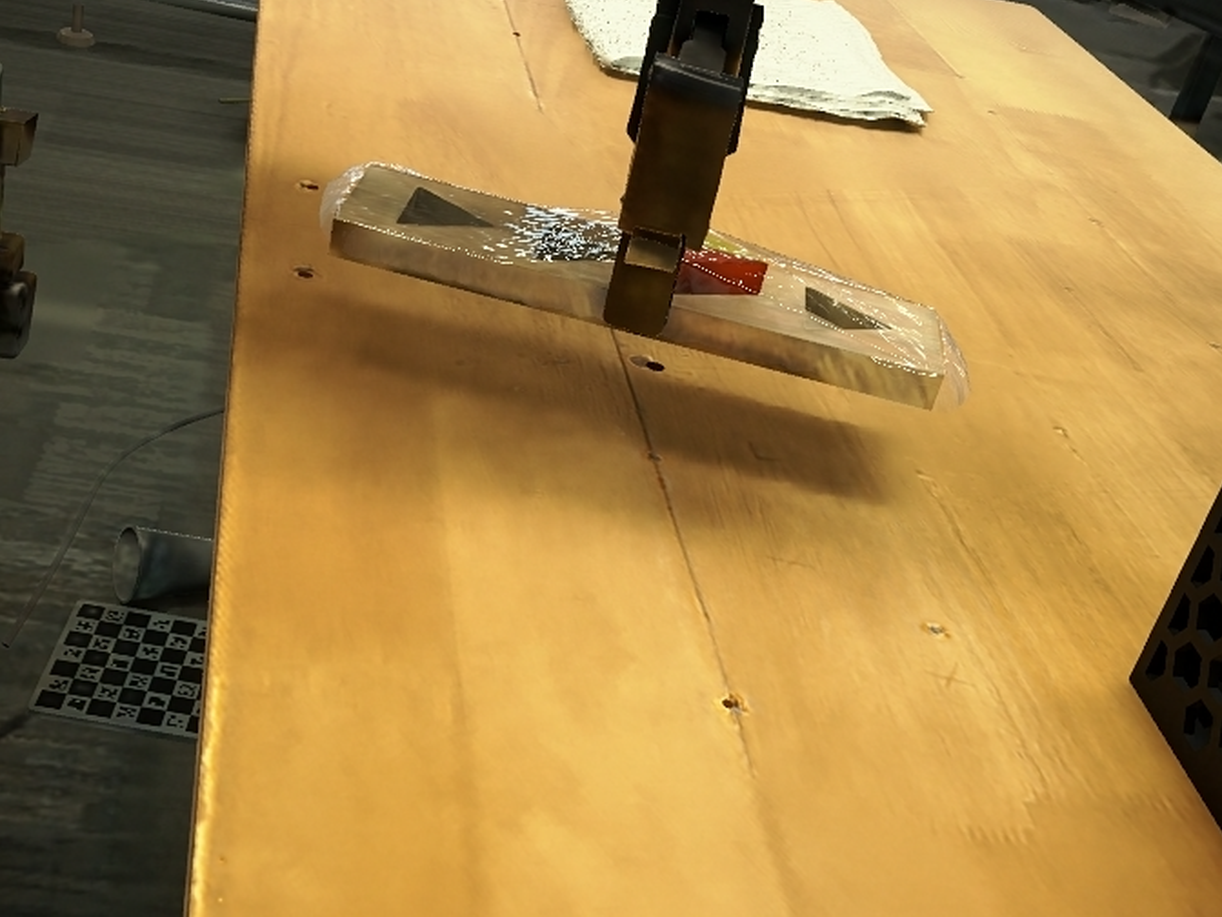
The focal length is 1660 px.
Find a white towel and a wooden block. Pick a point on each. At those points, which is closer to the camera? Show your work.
White towel: pixel (804, 48), depth ≈ 103.5 cm
Wooden block: pixel (773, 328), depth ≈ 55.9 cm
Depths: 55.9 < 103.5
Closer: wooden block
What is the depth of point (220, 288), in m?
2.458
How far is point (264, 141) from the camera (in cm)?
74.1
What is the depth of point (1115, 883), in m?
0.436
